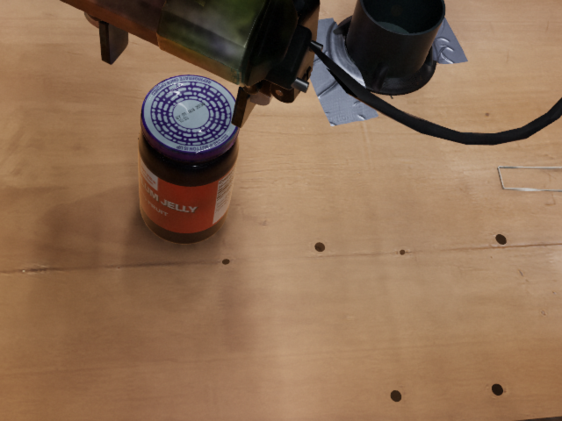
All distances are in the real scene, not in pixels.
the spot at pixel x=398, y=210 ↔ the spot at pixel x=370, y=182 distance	3.4 centimetres
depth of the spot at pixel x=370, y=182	63.0 centimetres
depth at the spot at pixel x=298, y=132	64.6 centimetres
